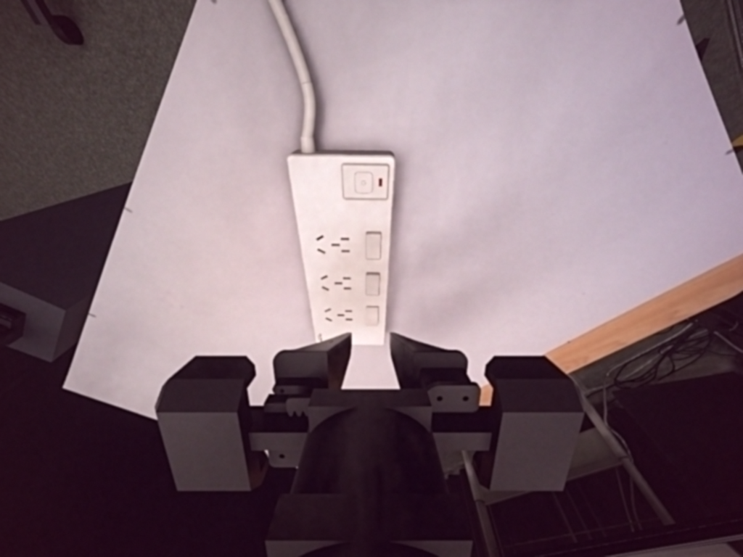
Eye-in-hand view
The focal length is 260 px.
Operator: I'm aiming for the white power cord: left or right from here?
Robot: Left.
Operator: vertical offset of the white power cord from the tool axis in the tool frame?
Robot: Up: 8.8 in.
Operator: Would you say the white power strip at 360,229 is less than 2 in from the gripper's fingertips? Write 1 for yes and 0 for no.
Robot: 0
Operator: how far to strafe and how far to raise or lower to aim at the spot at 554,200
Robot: Right: 6.9 in, up: 4.2 in.
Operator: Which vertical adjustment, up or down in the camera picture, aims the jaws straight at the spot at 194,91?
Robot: Up.
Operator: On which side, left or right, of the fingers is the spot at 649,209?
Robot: Right.
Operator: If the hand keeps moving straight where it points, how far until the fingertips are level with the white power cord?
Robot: 0.9 in.
